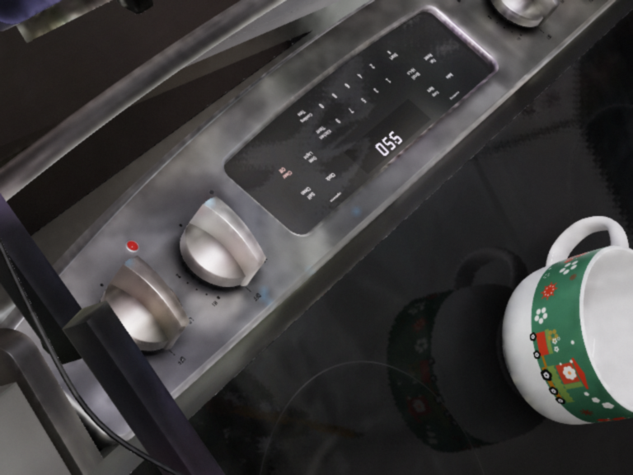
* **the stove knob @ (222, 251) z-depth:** 1.18 m
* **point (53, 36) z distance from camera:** 2.37 m
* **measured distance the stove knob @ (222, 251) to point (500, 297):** 0.28 m
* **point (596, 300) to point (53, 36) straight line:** 1.14 m
